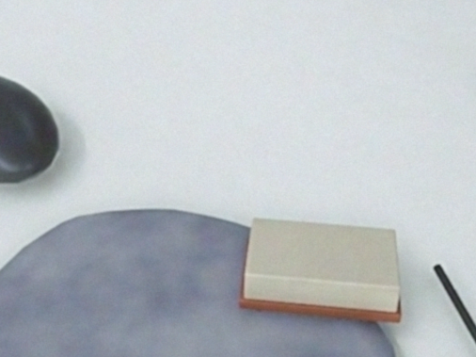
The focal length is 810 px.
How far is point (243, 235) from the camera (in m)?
0.365
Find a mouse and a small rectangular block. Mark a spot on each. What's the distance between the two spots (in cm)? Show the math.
Mouse: pixel (9, 140), depth ≈ 39.8 cm
Small rectangular block: pixel (341, 267), depth ≈ 31.9 cm
Gap across the image ≈ 15.8 cm
Depth gap = 39.8 - 31.9 = 7.9 cm
Total distance = sqrt(gap across the image^2 + depth gap^2) = sqrt(15.8^2 + 7.9^2) = 17.7 cm
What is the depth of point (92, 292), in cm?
33.7
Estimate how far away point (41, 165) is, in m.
0.399
